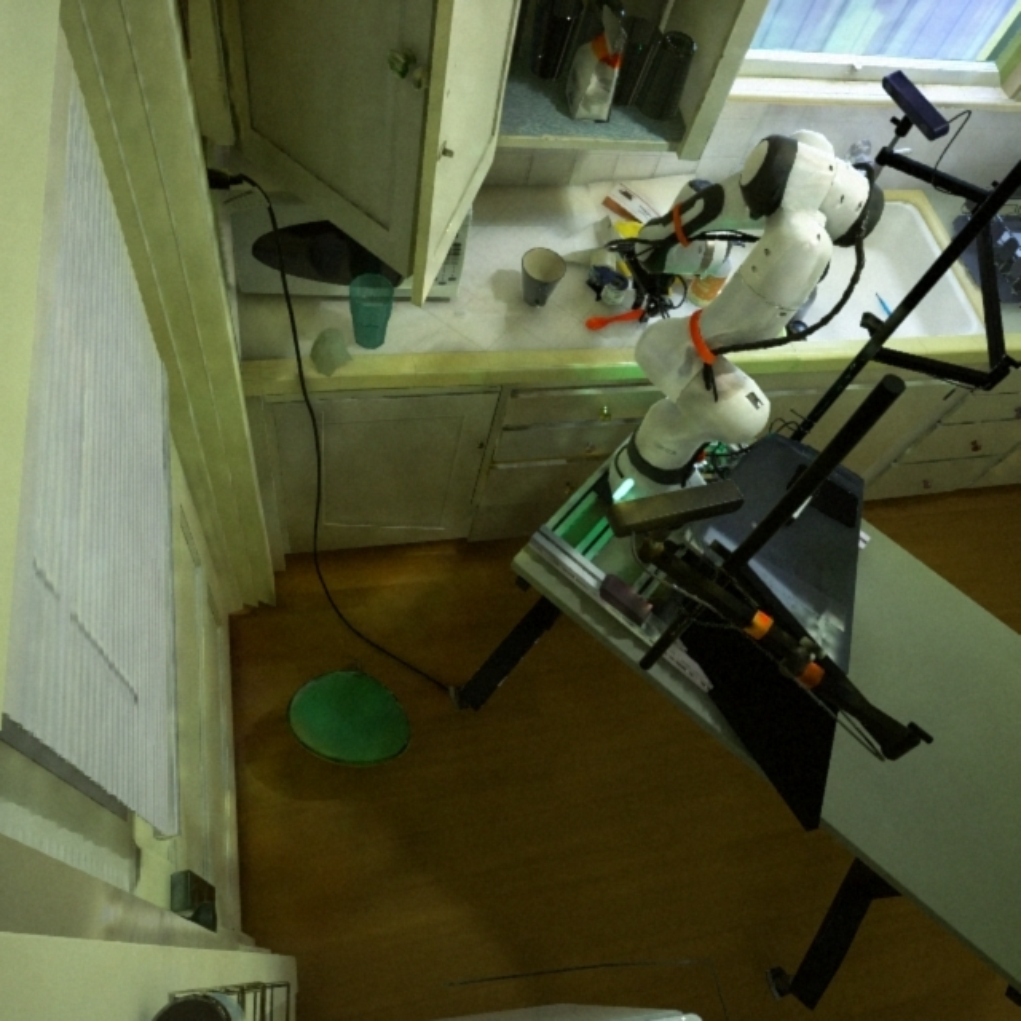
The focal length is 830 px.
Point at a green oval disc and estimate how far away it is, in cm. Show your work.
Pixel: (329, 715)
Endpoints: (290, 717), (404, 717)
Apparent size = 404 − 290 = 114 px
Actual size ≈ 27.7 cm
Distance = focal length × actual size / apparent size = 830 × 27.7 / 114 = 201.7 cm
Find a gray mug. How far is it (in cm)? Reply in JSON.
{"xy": [541, 284], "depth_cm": 177.7}
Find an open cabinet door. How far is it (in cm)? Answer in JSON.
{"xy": [449, 169], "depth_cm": 124.5}
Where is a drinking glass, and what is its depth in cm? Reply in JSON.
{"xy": [669, 77], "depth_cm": 160.0}
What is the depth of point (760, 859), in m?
2.286
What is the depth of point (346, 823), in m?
2.143
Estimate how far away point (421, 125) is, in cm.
112.9
